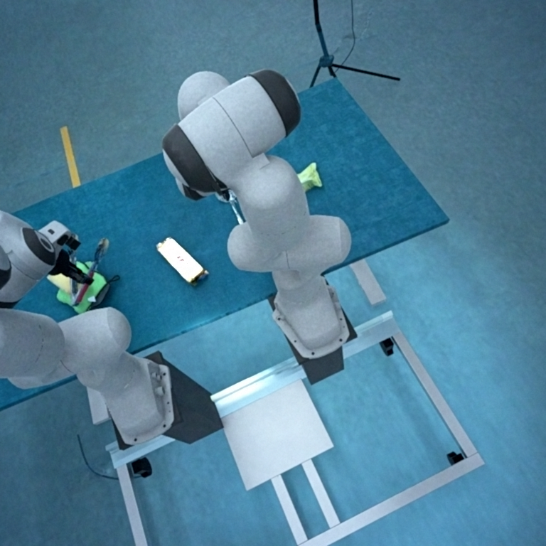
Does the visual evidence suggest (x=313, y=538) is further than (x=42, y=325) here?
Yes

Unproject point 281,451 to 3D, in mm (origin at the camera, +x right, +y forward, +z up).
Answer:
(32, 1652, -637)

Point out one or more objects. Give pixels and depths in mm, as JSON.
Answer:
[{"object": "snack packet", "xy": [170, 248], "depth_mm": 1386}]

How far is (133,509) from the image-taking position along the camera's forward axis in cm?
165.2

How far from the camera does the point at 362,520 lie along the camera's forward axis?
4.994 ft

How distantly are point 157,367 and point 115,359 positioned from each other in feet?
0.924

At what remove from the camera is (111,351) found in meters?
0.914

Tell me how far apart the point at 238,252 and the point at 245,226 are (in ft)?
0.185

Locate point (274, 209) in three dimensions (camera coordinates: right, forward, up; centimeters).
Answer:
(0.3, 69.5, 9.6)

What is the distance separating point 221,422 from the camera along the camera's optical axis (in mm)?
1716

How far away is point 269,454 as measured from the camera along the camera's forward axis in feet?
5.426

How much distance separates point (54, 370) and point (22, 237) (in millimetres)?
318

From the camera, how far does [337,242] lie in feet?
2.975

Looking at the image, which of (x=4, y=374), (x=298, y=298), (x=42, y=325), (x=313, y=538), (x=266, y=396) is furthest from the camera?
(x=266, y=396)

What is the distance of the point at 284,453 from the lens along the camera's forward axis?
1647 millimetres

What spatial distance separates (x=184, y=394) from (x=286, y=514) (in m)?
0.581

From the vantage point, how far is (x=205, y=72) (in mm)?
729

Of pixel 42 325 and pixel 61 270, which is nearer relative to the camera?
pixel 42 325
